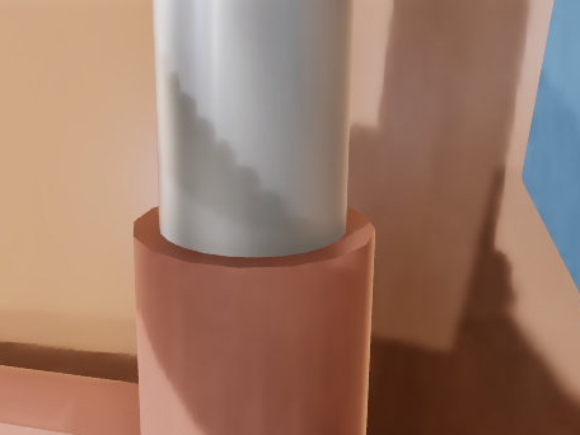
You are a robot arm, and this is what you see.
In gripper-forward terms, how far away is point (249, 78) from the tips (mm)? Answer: 10 millimeters
